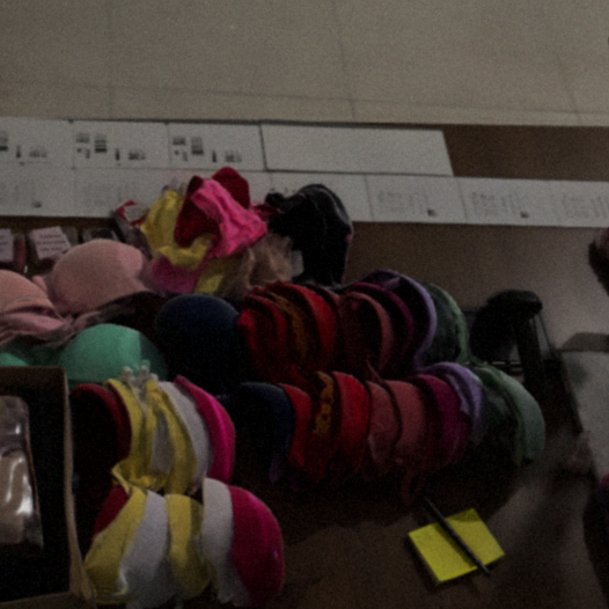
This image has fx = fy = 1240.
### What distance is the point at (52, 257) from the camera at? Report lengths in m. No need to be exact. Leave out the unit.
1.7

### What distance is the point at (49, 388) from the camera at? Report lengths in m. No need to be exact. Leave out the unit.
1.5

### What distance is the point at (500, 408) from the camera at? Report lengths in m. No need to be exact. Leave out the unit.
1.7

### What distance is the point at (129, 578) from the camera at? Report lengths in m. No need to be exact. Leave out the unit.
1.4

